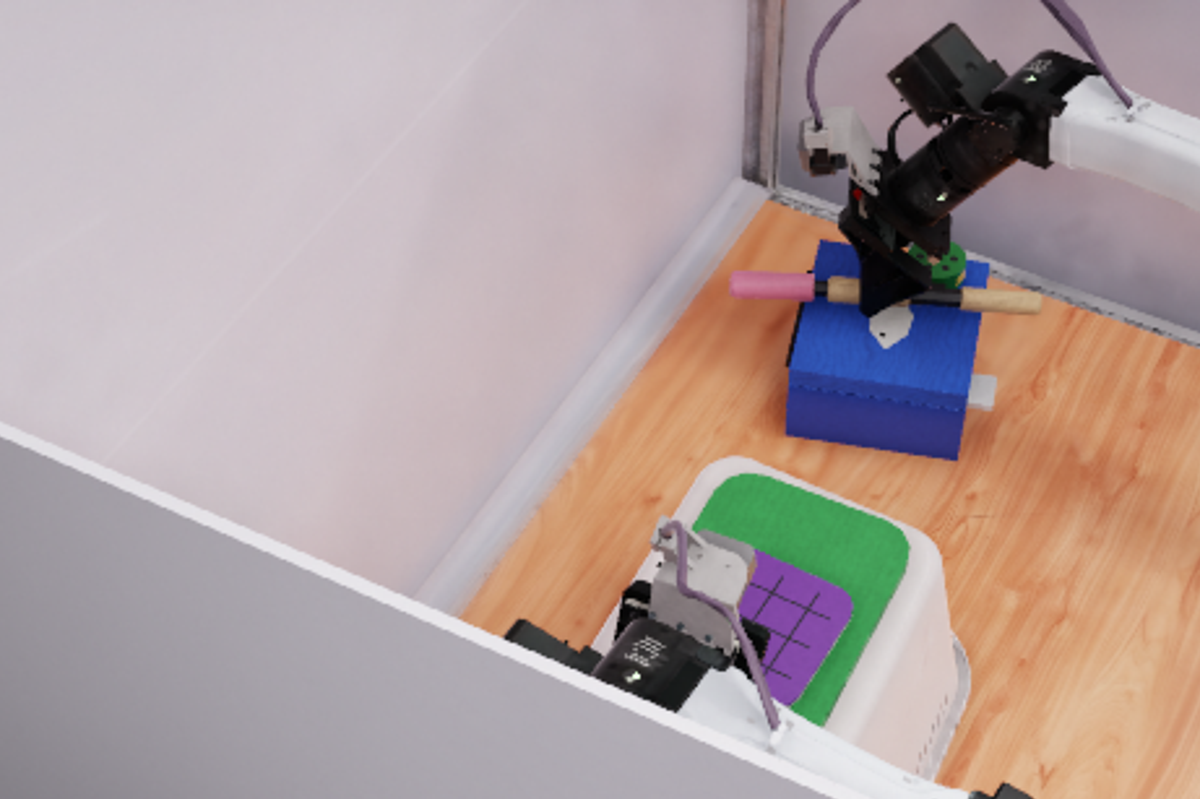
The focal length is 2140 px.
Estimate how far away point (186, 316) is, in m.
1.33
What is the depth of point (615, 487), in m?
1.89
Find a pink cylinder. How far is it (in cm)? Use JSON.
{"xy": [745, 282], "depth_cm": 189.0}
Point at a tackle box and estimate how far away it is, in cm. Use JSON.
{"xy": [896, 378], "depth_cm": 184.6}
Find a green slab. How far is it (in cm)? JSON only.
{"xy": [777, 508], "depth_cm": 163.2}
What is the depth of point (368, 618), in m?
0.65
